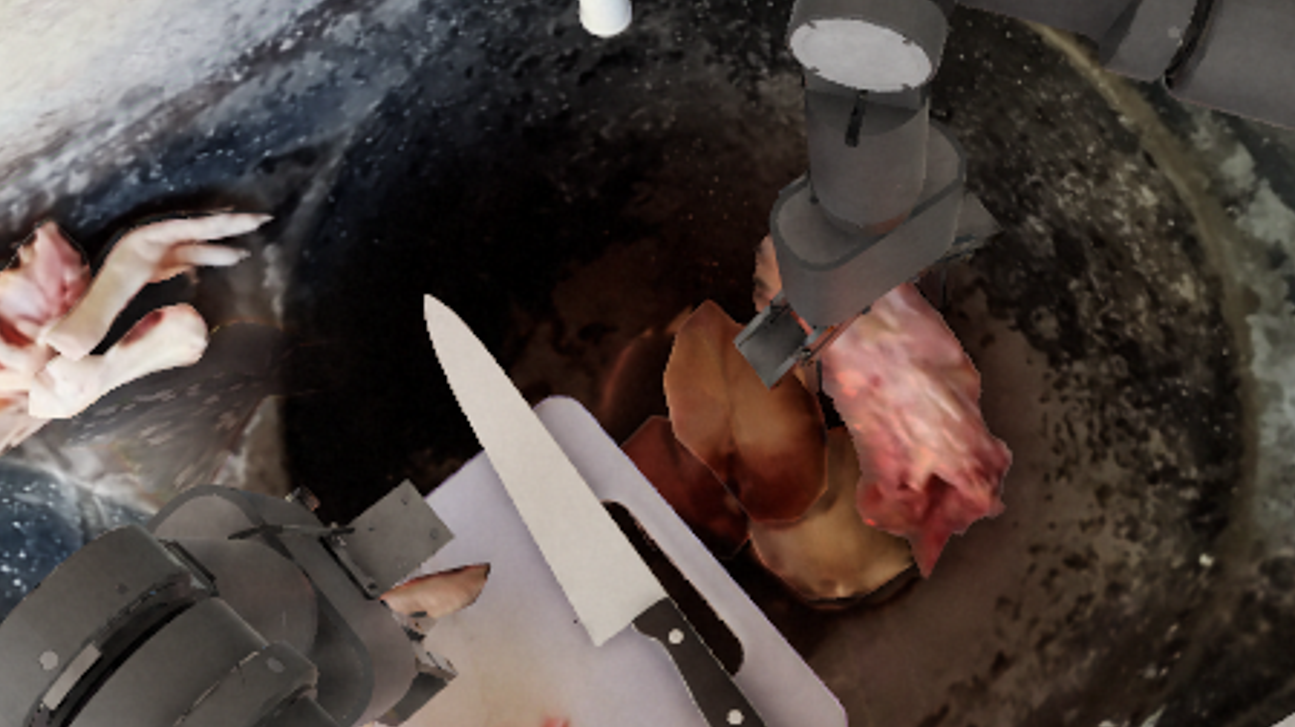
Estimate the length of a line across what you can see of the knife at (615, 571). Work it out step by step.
True size: about 3.9 cm
Endpoints: (571, 605), (640, 554)
Apparent size = sqrt((640 - 571)^2 + (605 - 554)^2) = 86 px
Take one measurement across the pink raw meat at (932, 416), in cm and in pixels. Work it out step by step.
True size: about 7.6 cm
Endpoints: (859, 466), (980, 385)
Apparent size = sqrt((980 - 859)^2 + (466 - 385)^2) = 146 px
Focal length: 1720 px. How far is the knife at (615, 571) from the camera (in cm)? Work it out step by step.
Distance = focal length * true size / apparent size = 1720 * 3.9 / 86 = 78.0 cm
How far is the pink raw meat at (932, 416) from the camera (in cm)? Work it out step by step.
Distance = focal length * true size / apparent size = 1720 * 7.6 / 146 = 89.5 cm
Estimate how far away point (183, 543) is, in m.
0.446
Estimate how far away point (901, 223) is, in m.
0.753
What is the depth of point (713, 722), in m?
0.757
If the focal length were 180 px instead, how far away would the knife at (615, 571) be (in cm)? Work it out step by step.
Distance = focal length * true size / apparent size = 180 * 3.9 / 86 = 8.2 cm
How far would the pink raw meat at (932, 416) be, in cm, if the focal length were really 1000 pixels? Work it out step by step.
Distance = focal length * true size / apparent size = 1000 * 7.6 / 146 = 52.1 cm
